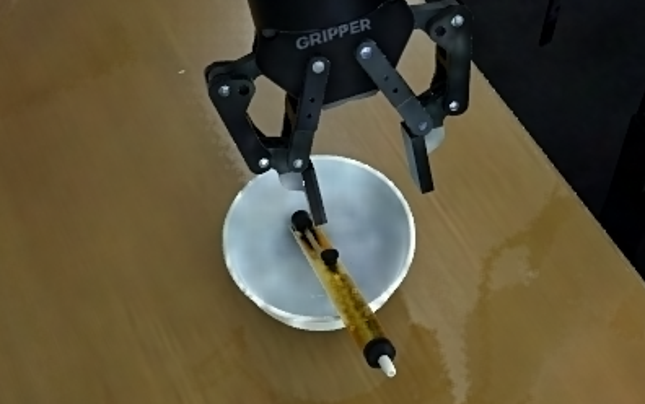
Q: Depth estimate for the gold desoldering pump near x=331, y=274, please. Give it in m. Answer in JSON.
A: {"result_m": 0.664}
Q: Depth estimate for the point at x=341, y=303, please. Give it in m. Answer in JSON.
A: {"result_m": 0.639}
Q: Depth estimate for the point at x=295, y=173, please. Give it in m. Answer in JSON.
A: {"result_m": 0.567}
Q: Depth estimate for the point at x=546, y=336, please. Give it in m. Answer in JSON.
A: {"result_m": 0.715}
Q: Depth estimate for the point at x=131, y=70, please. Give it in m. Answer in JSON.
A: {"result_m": 0.859}
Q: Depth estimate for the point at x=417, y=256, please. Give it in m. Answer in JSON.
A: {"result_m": 0.753}
